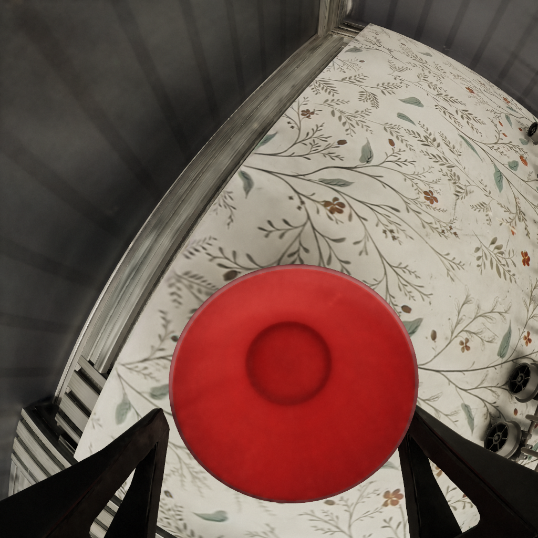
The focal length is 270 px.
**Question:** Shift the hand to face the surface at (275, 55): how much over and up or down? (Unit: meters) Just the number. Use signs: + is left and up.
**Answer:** 0.00, 0.27

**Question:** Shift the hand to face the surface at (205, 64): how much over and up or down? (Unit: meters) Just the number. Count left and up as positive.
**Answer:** 0.07, 0.20

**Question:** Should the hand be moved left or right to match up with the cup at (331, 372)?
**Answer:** right

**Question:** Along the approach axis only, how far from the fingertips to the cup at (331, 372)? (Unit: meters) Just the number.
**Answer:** 0.06

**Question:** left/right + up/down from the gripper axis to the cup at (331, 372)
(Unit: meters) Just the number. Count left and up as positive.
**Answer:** -0.03, -0.03

